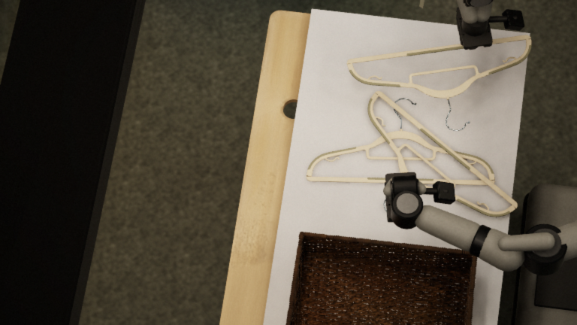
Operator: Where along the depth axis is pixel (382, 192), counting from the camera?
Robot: About 4.4 meters.
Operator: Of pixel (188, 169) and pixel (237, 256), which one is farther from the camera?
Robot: Pixel (188, 169).
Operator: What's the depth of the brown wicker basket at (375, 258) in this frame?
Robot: About 4.3 meters.
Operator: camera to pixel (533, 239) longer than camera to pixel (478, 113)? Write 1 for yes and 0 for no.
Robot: 0
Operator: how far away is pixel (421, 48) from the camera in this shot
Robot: About 4.5 meters.
